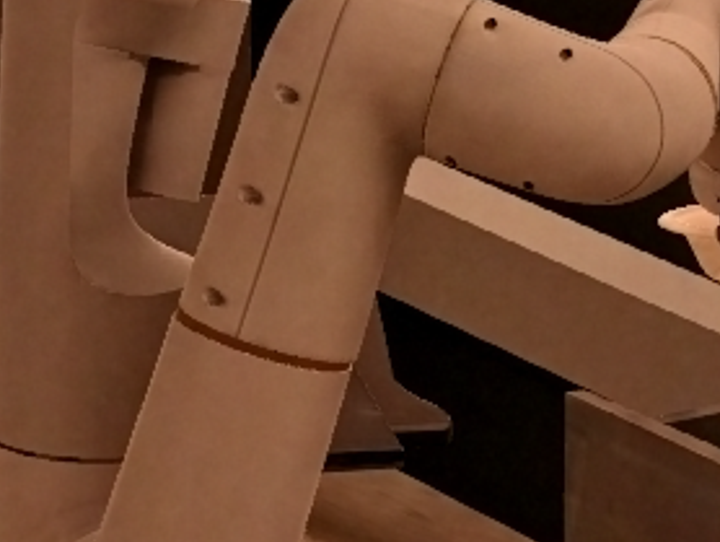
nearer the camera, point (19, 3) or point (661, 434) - Point (19, 3).
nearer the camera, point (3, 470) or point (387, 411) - Point (3, 470).
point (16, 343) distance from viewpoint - 366 centimeters.
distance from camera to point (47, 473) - 367 centimeters.
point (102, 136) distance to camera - 363 centimeters.
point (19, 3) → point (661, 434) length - 77 centimeters.
